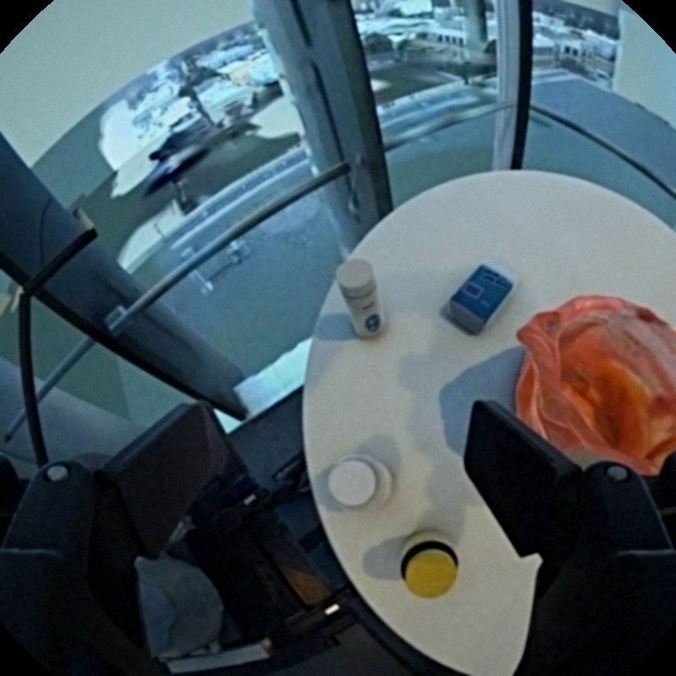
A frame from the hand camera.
- Checking: how far is the surface at (407, 593) from the blue box at (489, 292)?
- 38.1 centimeters.
- Give me the depth of the tall white cylindrical bottle at (363, 305).
- 34.1 centimeters.
- The blue box at (489, 292) is less than 67 centimeters from camera, true?
- Yes.
- In this picture, how far from the camera is the surface at (77, 430)?
- 122.4 centimeters.
